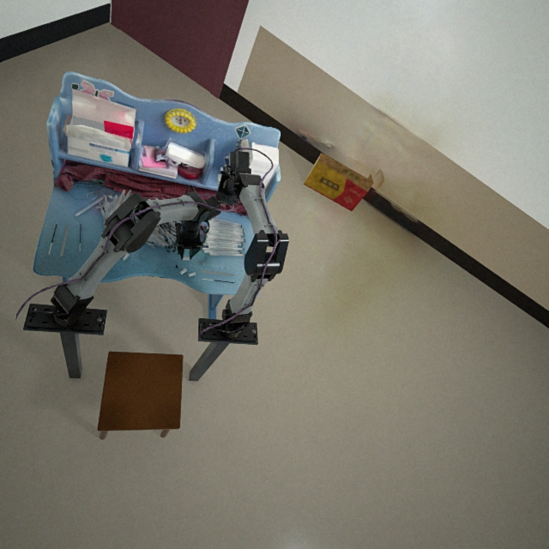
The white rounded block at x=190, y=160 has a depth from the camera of 135cm.
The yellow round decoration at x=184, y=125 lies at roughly 129cm from the camera.
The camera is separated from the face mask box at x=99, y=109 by 121cm.
